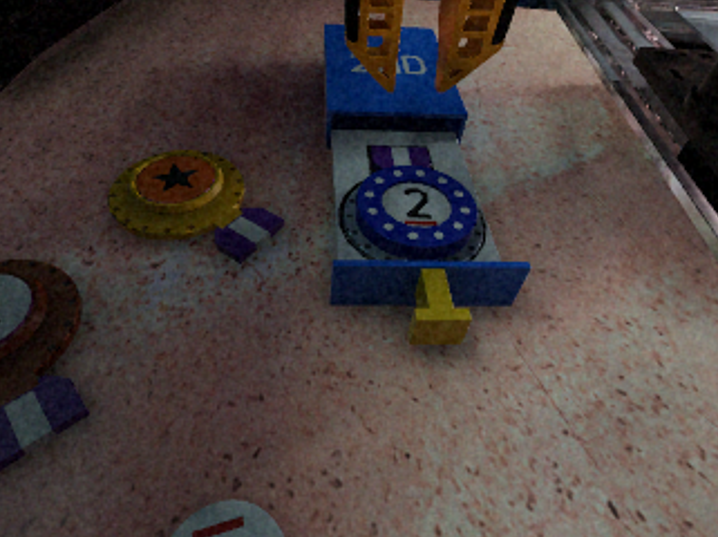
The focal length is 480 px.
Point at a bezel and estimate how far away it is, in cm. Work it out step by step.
Location: (457, 231)
Edges: (355, 213), (478, 213)
Apparent size = 478 - 355 = 123 px
True size ≈ 6.1 cm
Distance from the camera = focal length · true size / apparent size = 480 · 6.1 / 123 = 23.8 cm
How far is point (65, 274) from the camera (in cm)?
22.0
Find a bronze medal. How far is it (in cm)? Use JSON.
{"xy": [16, 399], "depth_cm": 17.8}
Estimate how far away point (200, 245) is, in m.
0.245
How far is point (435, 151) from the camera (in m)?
0.294
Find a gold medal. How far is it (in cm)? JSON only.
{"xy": [242, 245], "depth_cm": 23.9}
